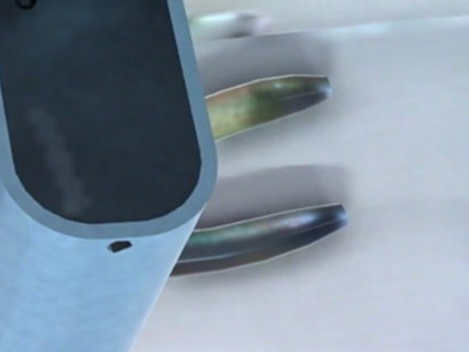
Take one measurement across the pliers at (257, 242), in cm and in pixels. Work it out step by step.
Actual size ~ 1.5 cm
Opposite edges: (252, 218), (261, 262)
Apparent size = sqrt((261 - 252)**2 + (262 - 218)**2) = 45 px
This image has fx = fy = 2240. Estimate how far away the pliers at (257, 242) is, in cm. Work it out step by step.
Depth = focal length * actual size / apparent size = 2240 * 1.5 / 45 = 74.7 cm
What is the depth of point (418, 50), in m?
0.763
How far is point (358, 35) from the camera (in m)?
0.765
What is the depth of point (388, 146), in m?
0.745
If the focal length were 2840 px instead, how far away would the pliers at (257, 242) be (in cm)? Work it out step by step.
Depth = focal length * actual size / apparent size = 2840 * 1.5 / 45 = 94.7 cm
